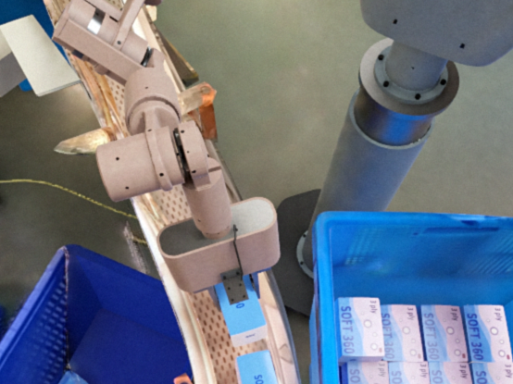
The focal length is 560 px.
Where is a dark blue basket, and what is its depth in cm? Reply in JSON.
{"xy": [123, 365], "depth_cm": 173.0}
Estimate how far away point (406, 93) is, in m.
1.006
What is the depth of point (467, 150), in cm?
206.8
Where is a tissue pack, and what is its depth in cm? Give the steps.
Position in the image: (445, 323)
Edges: (437, 305), (446, 361)
Apparent size = sqrt((446 - 437)**2 + (361 - 305)**2) = 57 px
True size ~ 12.2 cm
Depth = focal length * true size / apparent size = 560 * 12.2 / 57 = 119.9 cm
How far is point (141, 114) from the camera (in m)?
0.613
